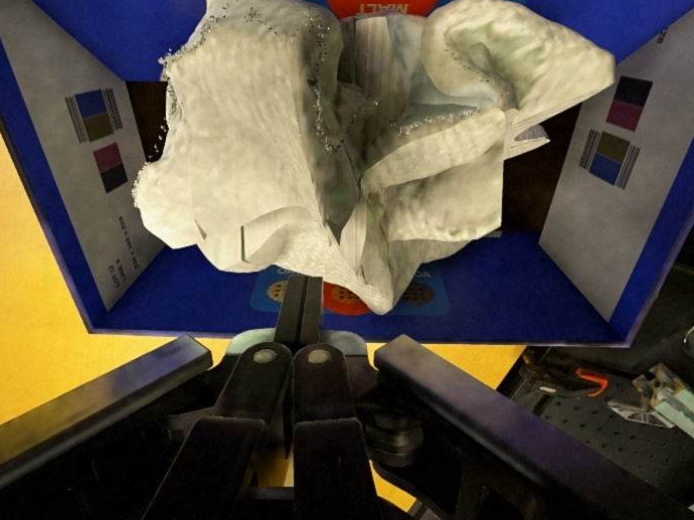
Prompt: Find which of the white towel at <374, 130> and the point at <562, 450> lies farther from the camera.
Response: the white towel at <374, 130>

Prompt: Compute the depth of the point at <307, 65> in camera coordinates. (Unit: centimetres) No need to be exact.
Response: approximately 10 centimetres

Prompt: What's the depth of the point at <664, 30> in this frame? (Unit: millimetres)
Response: approximately 166 millimetres

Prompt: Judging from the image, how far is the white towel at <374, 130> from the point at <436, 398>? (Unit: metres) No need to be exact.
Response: approximately 0.09 metres

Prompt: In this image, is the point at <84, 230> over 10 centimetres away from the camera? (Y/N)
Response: Y

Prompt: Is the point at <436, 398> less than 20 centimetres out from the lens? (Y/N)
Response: Y

